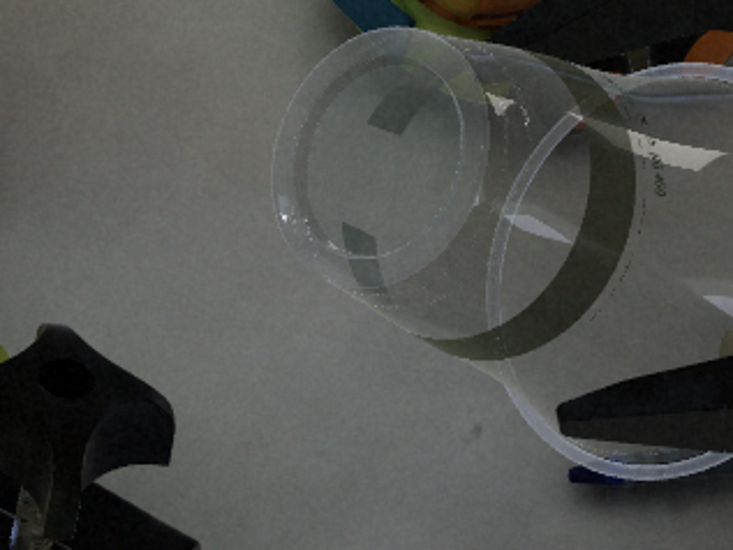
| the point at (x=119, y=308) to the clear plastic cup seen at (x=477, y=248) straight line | 17.2cm |
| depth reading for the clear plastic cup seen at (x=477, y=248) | 62.7cm |
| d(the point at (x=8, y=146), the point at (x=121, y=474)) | 10.9cm |
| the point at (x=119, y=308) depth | 77.9cm |
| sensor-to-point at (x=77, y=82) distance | 83.2cm |
